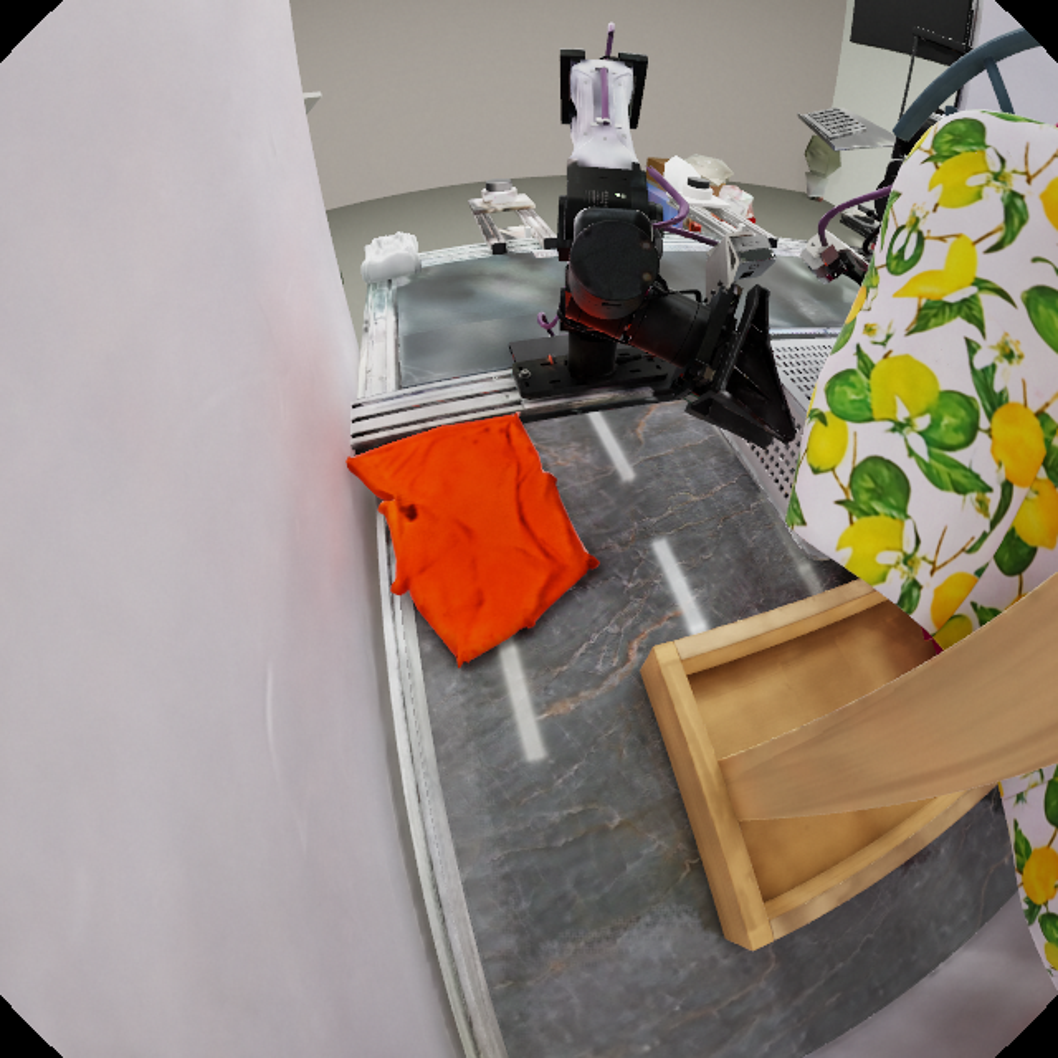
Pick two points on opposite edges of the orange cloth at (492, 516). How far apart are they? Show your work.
Real span ≈ 17.8 cm
Edge pixels: (395, 566), (556, 484)
Apparent span = √((556 − 395)² + (566 − 484)²) = 181 px
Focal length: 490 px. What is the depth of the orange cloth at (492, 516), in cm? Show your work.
Depth = focal length × real span / apparent span = 490 × 17.8 / 181 = 48.2 cm
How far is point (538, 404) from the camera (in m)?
0.59
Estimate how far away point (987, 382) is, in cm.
9.4
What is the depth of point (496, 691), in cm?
38.0
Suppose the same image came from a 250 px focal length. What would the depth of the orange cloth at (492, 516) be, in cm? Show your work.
Depth = focal length × real span / apparent span = 250 × 17.8 / 181 = 24.6 cm
